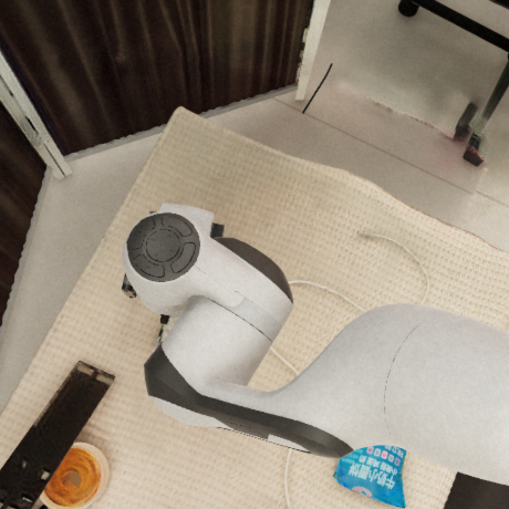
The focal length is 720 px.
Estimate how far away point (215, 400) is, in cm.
64.2
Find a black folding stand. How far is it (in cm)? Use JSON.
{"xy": [16, 488], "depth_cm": 85.3}
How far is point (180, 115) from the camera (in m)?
1.127
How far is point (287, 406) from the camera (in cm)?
58.0
